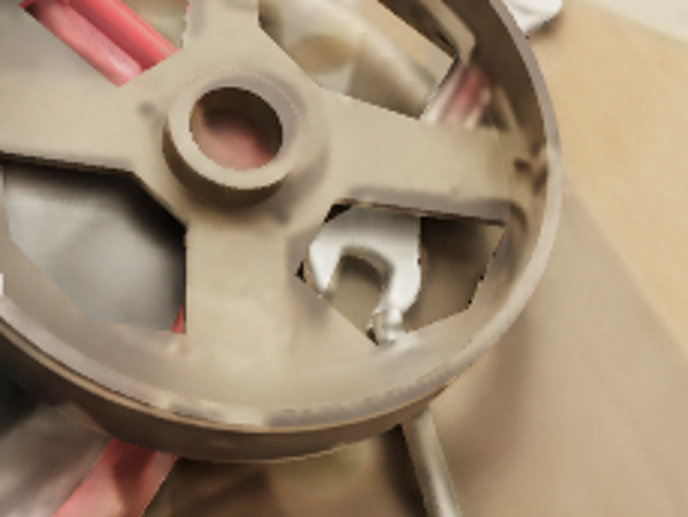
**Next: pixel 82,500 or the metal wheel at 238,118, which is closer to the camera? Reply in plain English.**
Pixel 82,500 is the nearer one.

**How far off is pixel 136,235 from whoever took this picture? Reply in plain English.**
It's 28.9 cm away.

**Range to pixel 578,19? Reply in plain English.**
Its depth is about 37.4 cm.

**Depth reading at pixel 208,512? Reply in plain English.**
27.1 cm or so.

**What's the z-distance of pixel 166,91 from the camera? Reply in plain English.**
Pixel 166,91 sits about 29.7 cm away.

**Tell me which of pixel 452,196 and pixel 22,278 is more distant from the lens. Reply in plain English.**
That's pixel 452,196.

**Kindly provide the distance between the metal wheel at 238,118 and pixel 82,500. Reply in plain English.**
Looks like 9.8 cm.

